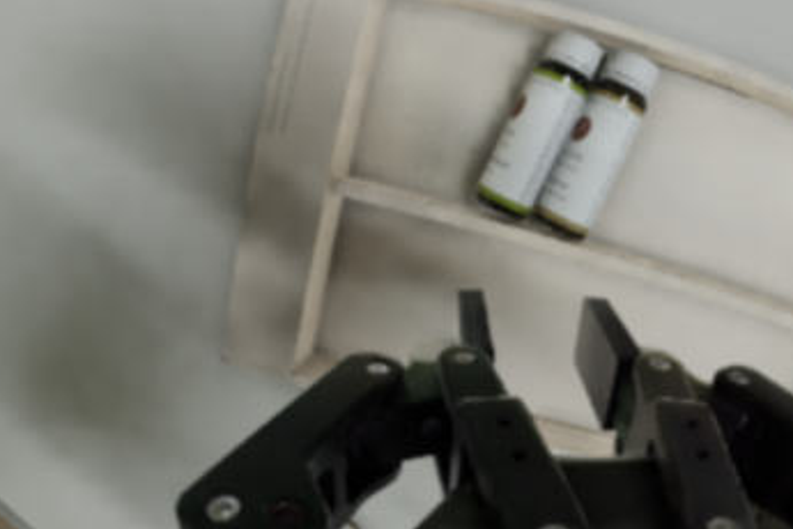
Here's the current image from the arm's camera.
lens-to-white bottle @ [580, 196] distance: 22 centimetres
